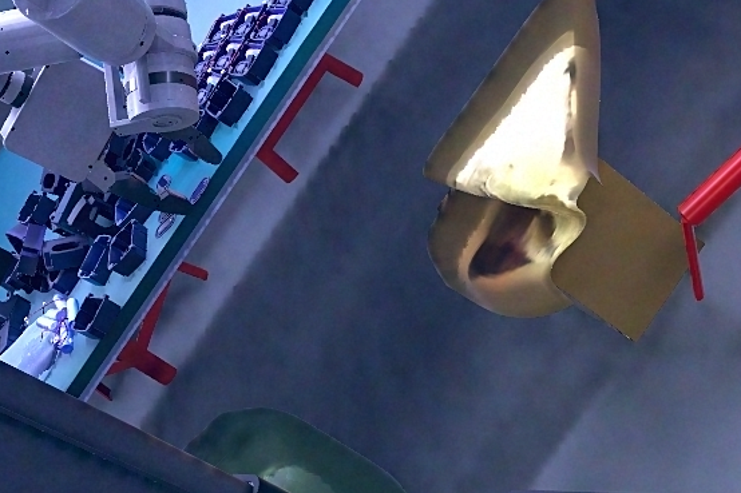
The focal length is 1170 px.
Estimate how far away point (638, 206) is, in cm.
186.2
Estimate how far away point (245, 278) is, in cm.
316.1
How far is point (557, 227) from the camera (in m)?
1.679
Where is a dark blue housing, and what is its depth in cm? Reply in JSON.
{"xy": [103, 309], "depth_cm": 173.5}
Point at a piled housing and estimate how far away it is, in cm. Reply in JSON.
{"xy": [87, 226], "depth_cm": 189.0}
